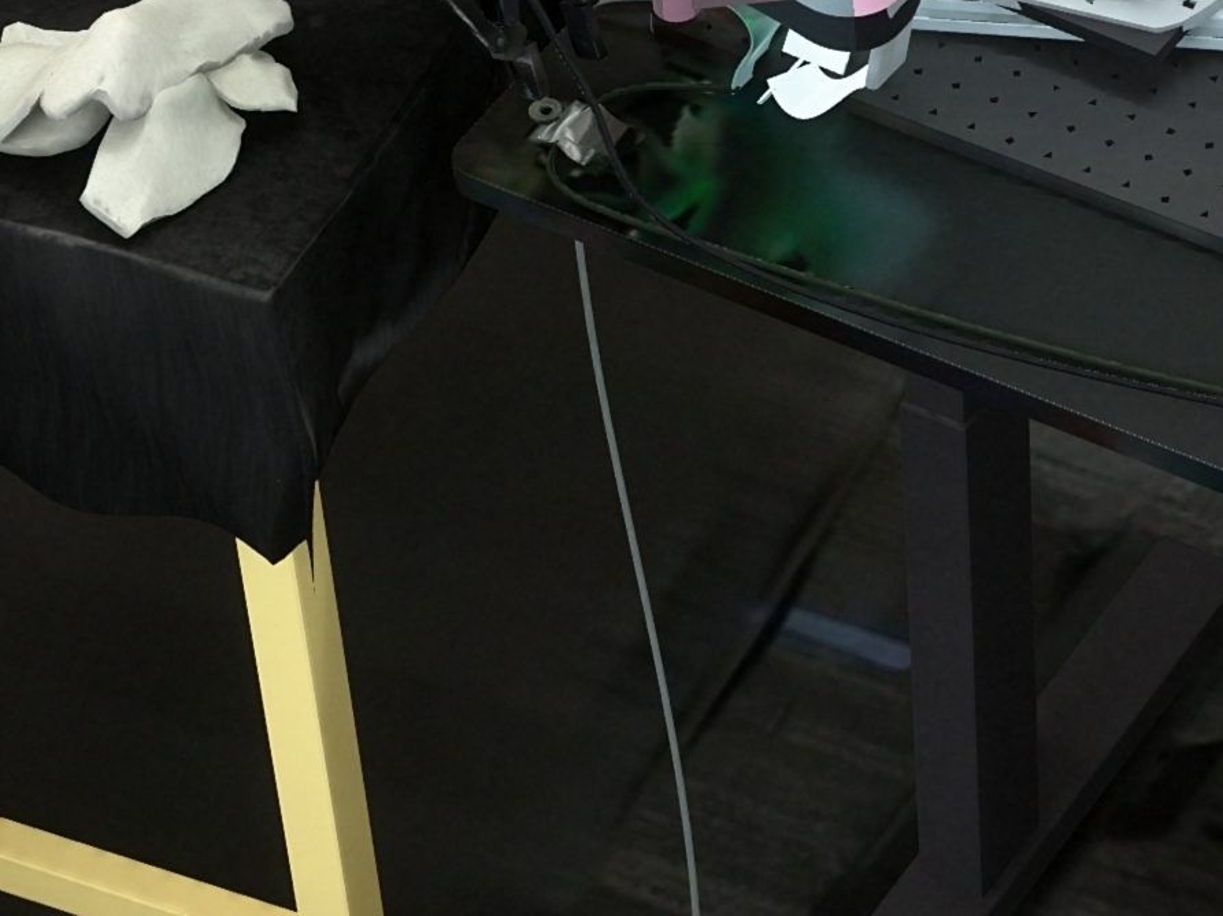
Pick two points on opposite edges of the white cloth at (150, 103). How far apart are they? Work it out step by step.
True span ~ 11.9 cm
Opposite edges: (128, 7), (176, 213)
Span in pixels = sqrt((176 - 128)**2 + (213 - 7)**2) = 212 px
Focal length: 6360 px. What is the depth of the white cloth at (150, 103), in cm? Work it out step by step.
Distance = focal length * true span / span in pixels = 6360 * 11.9 / 212 = 357.0 cm
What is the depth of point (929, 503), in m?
4.04
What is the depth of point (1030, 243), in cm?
357.3
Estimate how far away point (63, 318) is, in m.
3.60
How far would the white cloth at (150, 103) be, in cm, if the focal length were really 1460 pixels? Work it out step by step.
Distance = focal length * true span / span in pixels = 1460 * 11.9 / 212 = 82.0 cm
